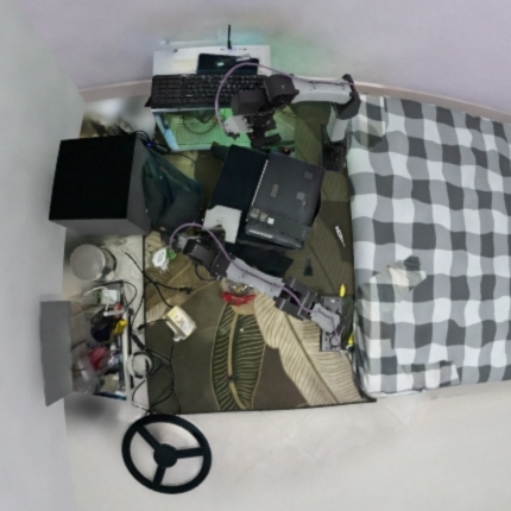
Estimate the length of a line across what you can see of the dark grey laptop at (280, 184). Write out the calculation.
True span ≈ 22.4 cm
Endpoints: (260, 178), (318, 197)
Span in the image = √((318 − 260)² + (197 − 178)²) = 61 px
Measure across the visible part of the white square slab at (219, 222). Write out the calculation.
True span ≈ 12.2 cm
Endpoints: (204, 219), (237, 226)
Span in the image = √((237 − 204)² + (226 − 219)²) = 34 px
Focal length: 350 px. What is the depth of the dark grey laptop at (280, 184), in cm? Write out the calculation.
Depth = focal length × true span / span in the image = 350 × 22.4 / 61 = 128.5 cm
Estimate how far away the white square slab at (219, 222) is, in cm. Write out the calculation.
Depth = focal length × true span / span in the image = 350 × 12.2 / 34 = 125.6 cm
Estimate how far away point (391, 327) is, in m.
1.39
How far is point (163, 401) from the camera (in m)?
1.41
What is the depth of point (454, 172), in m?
1.44
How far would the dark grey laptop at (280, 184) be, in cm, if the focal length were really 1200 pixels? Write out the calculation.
Depth = focal length × true span / span in the image = 1200 × 22.4 / 61 = 440.7 cm
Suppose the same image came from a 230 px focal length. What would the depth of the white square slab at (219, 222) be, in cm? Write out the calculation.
Depth = focal length × true span / span in the image = 230 × 12.2 / 34 = 82.5 cm
